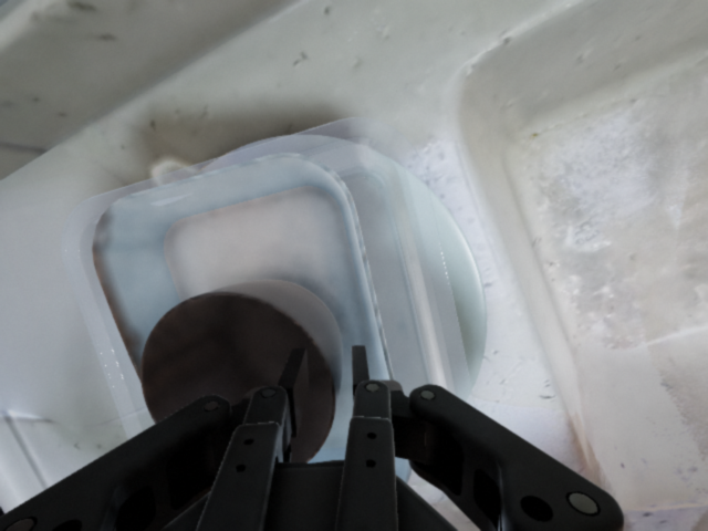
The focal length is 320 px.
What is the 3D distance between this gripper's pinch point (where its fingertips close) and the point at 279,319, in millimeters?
58

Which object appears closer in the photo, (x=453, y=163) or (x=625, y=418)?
(x=453, y=163)

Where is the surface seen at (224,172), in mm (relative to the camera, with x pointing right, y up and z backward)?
(-62, 45, -155)

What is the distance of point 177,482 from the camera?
0.335 feet

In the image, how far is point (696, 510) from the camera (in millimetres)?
227

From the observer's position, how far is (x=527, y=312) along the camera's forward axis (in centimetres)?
22.8

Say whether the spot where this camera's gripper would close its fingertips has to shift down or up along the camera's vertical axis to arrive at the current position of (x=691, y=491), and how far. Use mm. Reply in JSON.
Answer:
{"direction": "down", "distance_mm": 111}

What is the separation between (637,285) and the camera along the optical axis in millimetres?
305

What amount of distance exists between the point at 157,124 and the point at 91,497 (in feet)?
0.807

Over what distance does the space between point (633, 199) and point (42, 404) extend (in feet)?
1.904

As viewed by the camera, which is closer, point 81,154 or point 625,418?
point 81,154

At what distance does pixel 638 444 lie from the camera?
0.261 m

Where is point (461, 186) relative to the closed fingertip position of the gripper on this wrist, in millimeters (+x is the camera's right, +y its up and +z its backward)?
(84, 103, -58)

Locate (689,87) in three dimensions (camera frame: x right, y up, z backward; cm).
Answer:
(28.1, 14.9, -27.1)

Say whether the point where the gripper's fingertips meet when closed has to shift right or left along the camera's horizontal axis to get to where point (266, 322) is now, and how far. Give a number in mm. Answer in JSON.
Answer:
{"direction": "left", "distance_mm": 44}

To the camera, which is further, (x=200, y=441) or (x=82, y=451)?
(x=82, y=451)

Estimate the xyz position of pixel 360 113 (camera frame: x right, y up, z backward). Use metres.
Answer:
(0.004, 0.104, -0.220)

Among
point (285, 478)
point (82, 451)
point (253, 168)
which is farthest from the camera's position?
point (82, 451)

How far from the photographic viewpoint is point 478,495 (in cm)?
9.1

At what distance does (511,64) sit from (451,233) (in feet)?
0.410

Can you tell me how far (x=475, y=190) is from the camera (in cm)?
21.8

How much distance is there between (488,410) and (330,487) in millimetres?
203

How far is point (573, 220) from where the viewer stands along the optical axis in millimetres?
302

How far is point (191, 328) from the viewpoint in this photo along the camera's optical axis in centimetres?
17.9

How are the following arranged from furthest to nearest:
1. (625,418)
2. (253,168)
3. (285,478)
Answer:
(625,418)
(253,168)
(285,478)

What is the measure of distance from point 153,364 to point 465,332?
0.177 meters

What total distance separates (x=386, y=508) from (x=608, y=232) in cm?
34.0
